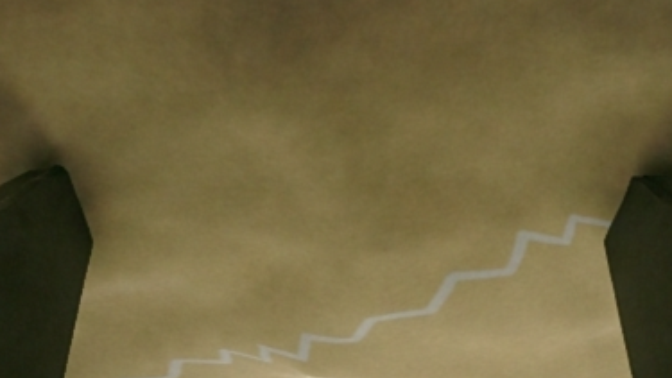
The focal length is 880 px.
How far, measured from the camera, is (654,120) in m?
0.122

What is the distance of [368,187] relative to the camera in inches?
4.99

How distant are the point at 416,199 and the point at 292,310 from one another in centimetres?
4.2

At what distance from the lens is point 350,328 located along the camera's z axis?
0.162 m

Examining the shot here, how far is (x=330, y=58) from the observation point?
108 mm

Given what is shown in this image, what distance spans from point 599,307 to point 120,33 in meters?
0.102

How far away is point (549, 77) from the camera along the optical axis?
0.384 ft

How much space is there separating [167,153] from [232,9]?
0.032 m

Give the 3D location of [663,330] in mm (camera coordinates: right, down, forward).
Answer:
(45, 20, 119)

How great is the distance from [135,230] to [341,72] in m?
0.055

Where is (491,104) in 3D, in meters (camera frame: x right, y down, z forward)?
(0.021, -0.012, 0.119)

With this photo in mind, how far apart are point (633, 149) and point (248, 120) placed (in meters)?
0.056

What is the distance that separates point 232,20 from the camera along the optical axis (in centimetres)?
10.4

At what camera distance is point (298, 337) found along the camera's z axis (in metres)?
0.168

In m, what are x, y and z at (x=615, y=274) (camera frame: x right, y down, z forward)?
(0.045, 0.014, 0.140)

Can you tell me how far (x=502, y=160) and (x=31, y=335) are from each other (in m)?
0.071

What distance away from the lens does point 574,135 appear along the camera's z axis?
127 mm

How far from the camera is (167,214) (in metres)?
0.142
